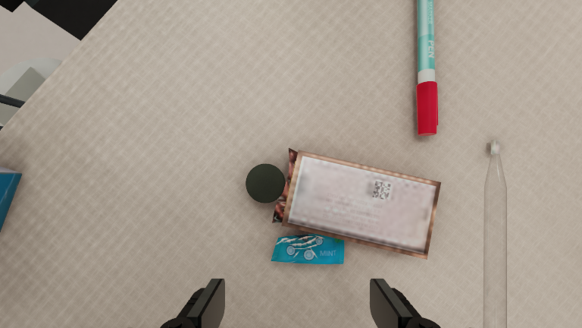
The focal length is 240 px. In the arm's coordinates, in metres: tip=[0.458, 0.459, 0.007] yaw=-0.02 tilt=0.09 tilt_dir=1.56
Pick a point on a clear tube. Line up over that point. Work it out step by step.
Clear tube: pixel (492, 223)
Where the gripper would land: (295, 261)
Error right in the image ≈ 0.159 m
Error up in the image ≈ 0.031 m
Image right, in the arm's axes = (cos(yaw), sin(yaw)) = (cos(-0.02), sin(-0.02)) = (1.000, -0.020)
Image up, in the arm's axes = (-sin(yaw), cos(yaw)) = (0.020, 1.000)
Move = error right × image right + error up × image up = 0.159 × (1.000, -0.020) + 0.031 × (0.020, 1.000) = (0.160, 0.028) m
Target = tip + move = (0.458, 0.459) + (0.160, 0.028) = (0.618, 0.487) m
Length of the move = √(0.160² + 0.028²) = 0.162 m
Lined up before moving (within 0.02 m)? 0.162 ≥ 0.02, so no
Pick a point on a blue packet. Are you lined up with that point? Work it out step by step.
Blue packet: pixel (288, 251)
Where the gripper would land: (295, 261)
Error right in the image ≈ -0.006 m
Error up in the image ≈ 0.009 m
Image right, in the arm's axes = (cos(yaw), sin(yaw)) = (cos(-0.02), sin(-0.02)) = (1.000, -0.020)
Image up, in the arm's axes = (-sin(yaw), cos(yaw)) = (0.020, 1.000)
Move = error right × image right + error up × image up = -0.006 × (1.000, -0.020) + 0.009 × (0.020, 1.000) = (-0.006, 0.009) m
Target = tip + move = (0.458, 0.459) + (-0.006, 0.009) = (0.452, 0.468) m
Length of the move = √((-0.006)² + 0.009²) = 0.011 m
Lined up (within 0.02 m)? 0.011 < 0.02, so yes
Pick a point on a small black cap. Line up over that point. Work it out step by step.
Small black cap: pixel (271, 183)
Where the gripper would land: (295, 261)
Error right in the image ≈ -0.018 m
Error up in the image ≈ 0.065 m
Image right, in the arm's axes = (cos(yaw), sin(yaw)) = (cos(-0.02), sin(-0.02)) = (1.000, -0.020)
Image up, in the arm's axes = (-sin(yaw), cos(yaw)) = (0.020, 1.000)
Move = error right × image right + error up × image up = -0.018 × (1.000, -0.020) + 0.065 × (0.020, 1.000) = (-0.017, 0.065) m
Target = tip + move = (0.458, 0.459) + (-0.017, 0.065) = (0.441, 0.524) m
Length of the move = √((-0.017)² + 0.065²) = 0.067 m
Lined up before moving (within 0.02 m)? 0.067 ≥ 0.02, so no
